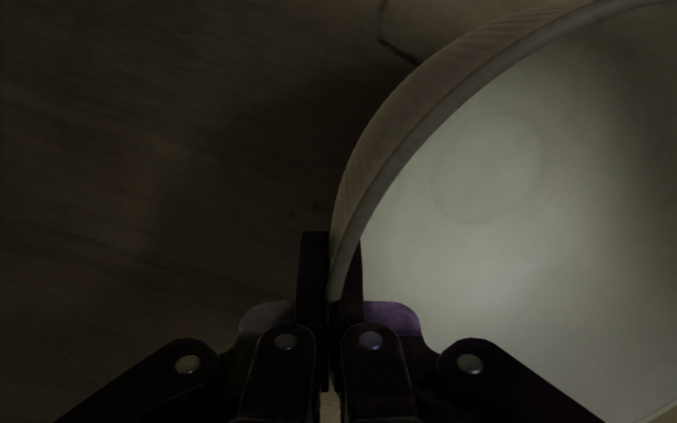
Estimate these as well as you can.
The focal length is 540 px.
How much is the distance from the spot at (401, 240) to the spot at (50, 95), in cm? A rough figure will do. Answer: The distance is about 13 cm.
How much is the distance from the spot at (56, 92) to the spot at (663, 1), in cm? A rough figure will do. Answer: The distance is about 18 cm.
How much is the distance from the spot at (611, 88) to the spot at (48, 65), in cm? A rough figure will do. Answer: The distance is about 19 cm.
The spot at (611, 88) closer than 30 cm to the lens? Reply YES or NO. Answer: YES.
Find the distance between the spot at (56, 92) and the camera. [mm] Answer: I'd estimate 181 mm.
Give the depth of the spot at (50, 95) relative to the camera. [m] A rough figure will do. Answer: About 0.18 m.
